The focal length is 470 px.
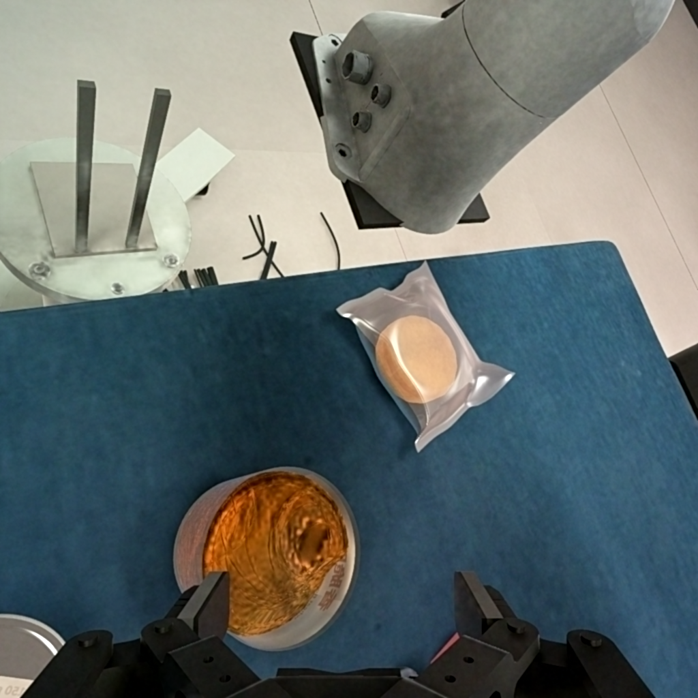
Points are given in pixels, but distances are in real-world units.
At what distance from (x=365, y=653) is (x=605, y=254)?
1.816ft

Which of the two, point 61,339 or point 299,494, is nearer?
point 299,494

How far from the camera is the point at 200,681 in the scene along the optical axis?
4.04 inches

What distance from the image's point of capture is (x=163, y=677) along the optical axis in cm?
11.5

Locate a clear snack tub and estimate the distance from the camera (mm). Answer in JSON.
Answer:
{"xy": [271, 517], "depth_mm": 230}

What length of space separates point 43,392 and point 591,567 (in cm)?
45.6

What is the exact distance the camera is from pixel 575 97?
0.328m

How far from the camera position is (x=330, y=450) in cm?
33.1

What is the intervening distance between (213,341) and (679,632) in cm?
51.8

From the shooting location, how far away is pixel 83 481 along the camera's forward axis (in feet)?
0.832

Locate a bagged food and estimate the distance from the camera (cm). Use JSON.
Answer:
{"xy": [395, 332], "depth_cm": 35.6}

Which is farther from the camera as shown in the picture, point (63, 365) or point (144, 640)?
point (63, 365)

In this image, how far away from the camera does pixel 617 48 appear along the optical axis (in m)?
0.290

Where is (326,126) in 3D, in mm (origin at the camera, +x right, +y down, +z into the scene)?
(-20, -199, 418)

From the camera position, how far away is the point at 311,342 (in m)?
0.351

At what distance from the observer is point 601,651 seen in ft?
0.400

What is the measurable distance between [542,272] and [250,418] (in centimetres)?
38.3

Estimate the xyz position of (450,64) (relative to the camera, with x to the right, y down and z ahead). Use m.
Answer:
(0.073, -0.205, 0.336)

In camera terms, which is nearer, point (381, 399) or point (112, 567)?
point (112, 567)
